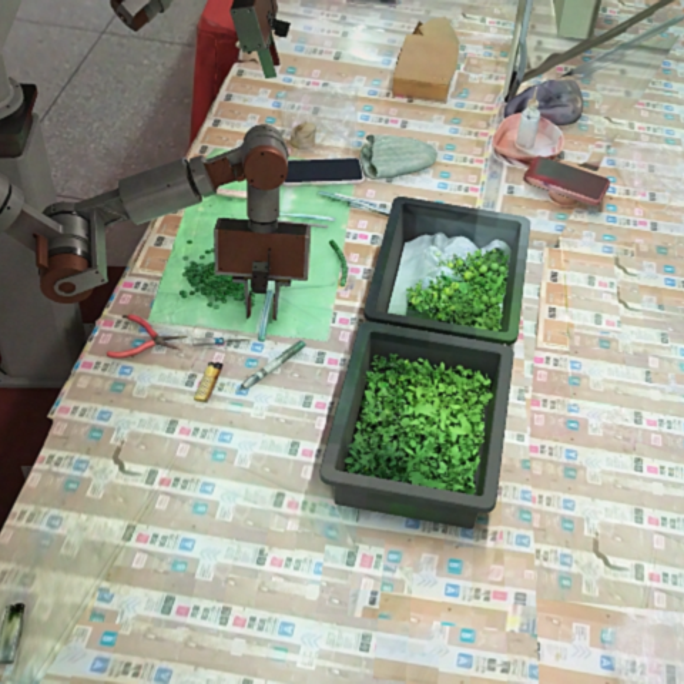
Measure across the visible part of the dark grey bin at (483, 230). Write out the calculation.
True size ~ 25.2 cm
Opposite edges: (377, 257), (524, 282)
Apparent size = sqrt((524 - 377)**2 + (282 - 257)**2) = 149 px
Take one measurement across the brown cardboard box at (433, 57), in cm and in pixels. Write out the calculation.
True size ~ 12.8 cm
Opposite edges: (399, 53), (457, 61)
Apparent size = sqrt((457 - 399)**2 + (61 - 53)**2) = 59 px
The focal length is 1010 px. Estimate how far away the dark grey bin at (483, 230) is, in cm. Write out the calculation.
Distance from the camera = focal length * true size / apparent size = 1010 * 25.2 / 149 = 170.8 cm
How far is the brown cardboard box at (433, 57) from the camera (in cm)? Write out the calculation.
Distance from the camera = focal length * true size / apparent size = 1010 * 12.8 / 59 = 219.1 cm
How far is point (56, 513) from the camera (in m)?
1.434
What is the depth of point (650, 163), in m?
2.139
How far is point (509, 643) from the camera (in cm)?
135.6
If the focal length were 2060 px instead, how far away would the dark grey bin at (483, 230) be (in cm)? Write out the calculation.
Distance from the camera = focal length * true size / apparent size = 2060 * 25.2 / 149 = 348.4 cm
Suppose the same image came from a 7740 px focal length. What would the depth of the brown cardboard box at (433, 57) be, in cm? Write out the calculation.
Distance from the camera = focal length * true size / apparent size = 7740 * 12.8 / 59 = 1679.2 cm
